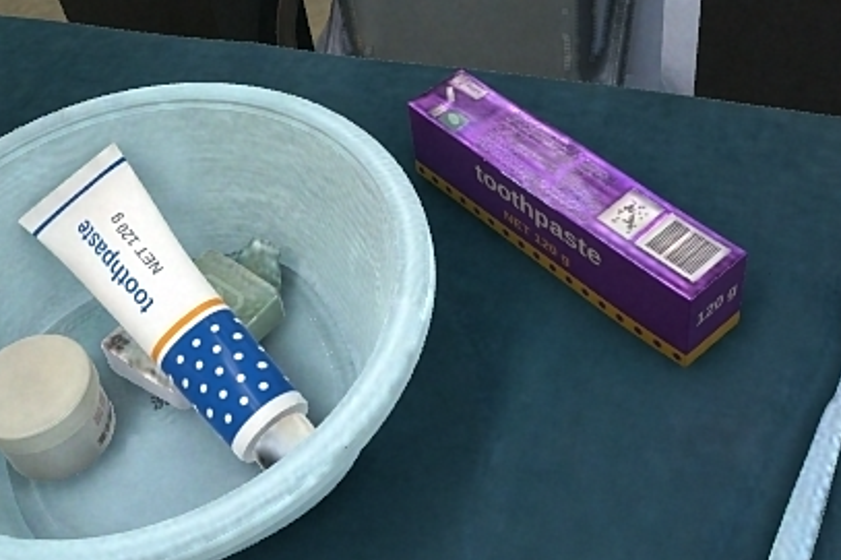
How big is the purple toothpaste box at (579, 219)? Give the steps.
True span ≈ 19.6 cm
Edge pixels: (407, 104), (737, 324)
Span in the image = √((737 - 407)² + (324 - 104)²) = 397 px
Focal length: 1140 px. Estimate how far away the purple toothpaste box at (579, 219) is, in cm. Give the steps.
Depth = focal length × true span / span in the image = 1140 × 19.6 / 397 = 56.3 cm
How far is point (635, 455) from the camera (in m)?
0.490
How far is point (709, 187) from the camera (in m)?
0.592
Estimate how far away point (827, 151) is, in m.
0.599
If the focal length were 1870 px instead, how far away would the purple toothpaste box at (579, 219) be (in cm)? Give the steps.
Depth = focal length × true span / span in the image = 1870 × 19.6 / 397 = 92.3 cm
